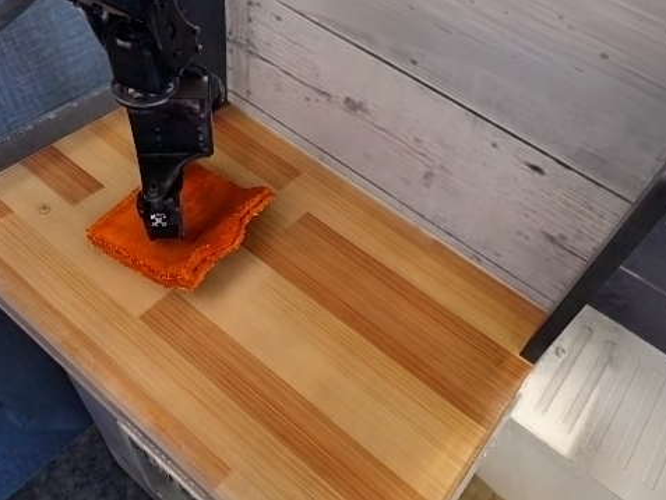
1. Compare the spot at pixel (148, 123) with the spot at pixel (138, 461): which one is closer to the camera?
The spot at pixel (148, 123).
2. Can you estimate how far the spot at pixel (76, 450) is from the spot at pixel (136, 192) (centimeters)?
56.5 cm.
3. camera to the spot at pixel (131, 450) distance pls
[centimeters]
50.3 cm.
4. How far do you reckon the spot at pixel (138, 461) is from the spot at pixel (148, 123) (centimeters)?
32.7 cm.
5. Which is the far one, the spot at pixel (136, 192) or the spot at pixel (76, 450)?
The spot at pixel (76, 450).
